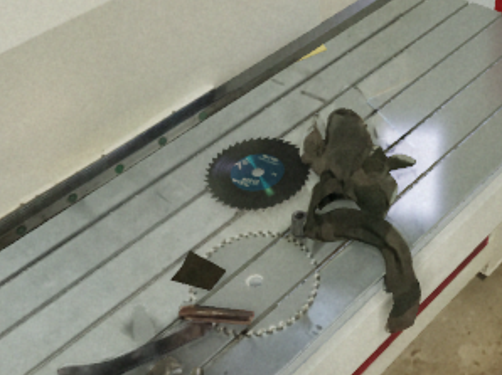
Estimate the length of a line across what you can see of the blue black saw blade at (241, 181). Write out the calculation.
Real size: about 17.9 cm
Edge pixels: (210, 197), (299, 153)
Size in the image = sqrt((299 - 210)^2 + (197 - 153)^2) = 99 px
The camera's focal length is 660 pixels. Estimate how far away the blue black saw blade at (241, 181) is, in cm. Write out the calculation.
Depth = focal length * real size / size in the image = 660 * 17.9 / 99 = 119.3 cm
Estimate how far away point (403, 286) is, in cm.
100.6
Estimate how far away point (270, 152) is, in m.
1.195
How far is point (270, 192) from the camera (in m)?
1.122
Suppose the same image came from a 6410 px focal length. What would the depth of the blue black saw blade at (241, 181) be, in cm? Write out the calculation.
Depth = focal length * real size / size in the image = 6410 * 17.9 / 99 = 1159.0 cm
